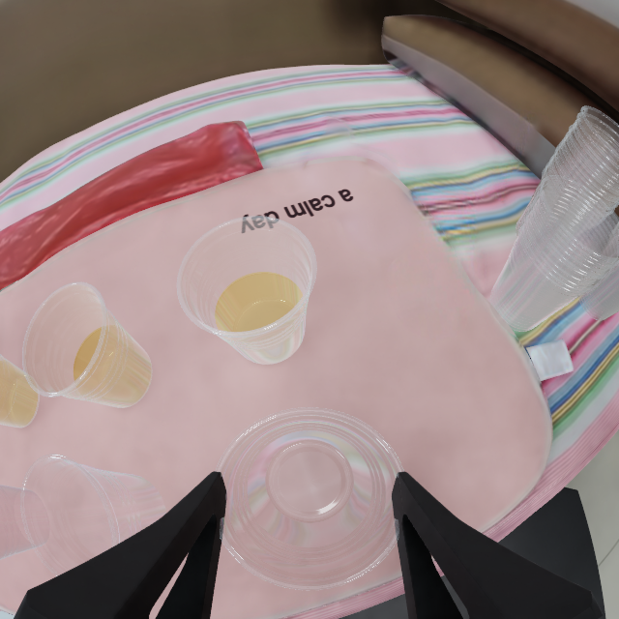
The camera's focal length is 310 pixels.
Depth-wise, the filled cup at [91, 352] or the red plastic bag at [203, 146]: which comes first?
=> the filled cup
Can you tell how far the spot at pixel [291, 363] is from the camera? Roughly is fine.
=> approx. 7 in
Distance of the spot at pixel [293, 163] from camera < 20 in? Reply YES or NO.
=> YES
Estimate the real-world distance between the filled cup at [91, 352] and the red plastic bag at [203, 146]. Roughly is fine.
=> approx. 9 in
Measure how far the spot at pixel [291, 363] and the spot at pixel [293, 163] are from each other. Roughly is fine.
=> approx. 8 in
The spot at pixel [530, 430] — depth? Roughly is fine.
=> approx. 6 in
